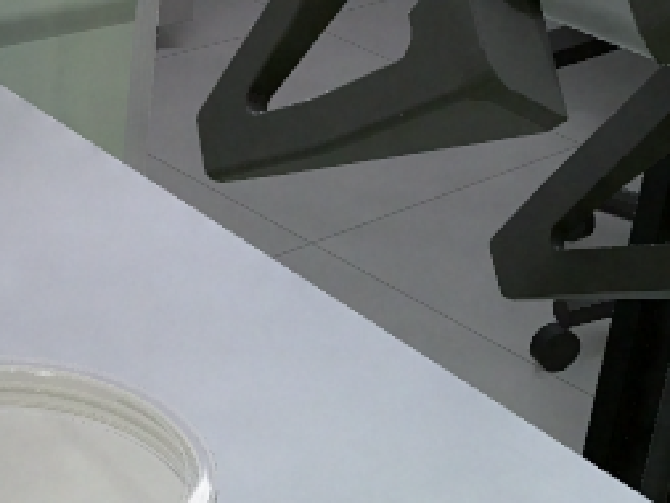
So how far away from us is the surface at 83,165 in this picture? Round it. Use a full sentence.
Answer: The z-distance from the camera to the surface at 83,165 is 87 cm.
Estimate the distance from the camera to the clear plastic container at 88,461. Round it. Use a full sentence.
Answer: Along the camera's viewing axis, the clear plastic container at 88,461 is 44 cm out.
Please compare the surface at 247,131 and the surface at 485,446 and say which is nearer to the camera. Use a full sentence.
Answer: Measured from the camera, the closer of the surface at 247,131 and the surface at 485,446 is the surface at 247,131.
